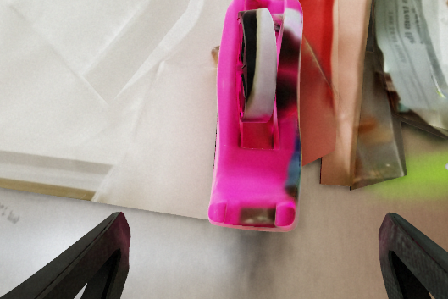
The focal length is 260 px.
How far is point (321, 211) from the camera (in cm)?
26.9
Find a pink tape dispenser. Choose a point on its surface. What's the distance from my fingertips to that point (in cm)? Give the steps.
Where the fingertips would meet: at (252, 227), depth ≈ 9.6 cm
Pink tape dispenser: at (248, 195), depth ≈ 18.5 cm
Forward = object depth - fingertip depth = 18.5 - 9.6 = 8.9 cm
Right of the fingertips ≈ -0.2 cm
Down from the fingertips ≈ 1.3 cm
Distance = √(forward² + right² + down²) = √(8.9² + (-0.2)² + 1.3²) = 9.0 cm
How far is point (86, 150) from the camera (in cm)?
27.8
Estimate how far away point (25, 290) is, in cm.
6.1
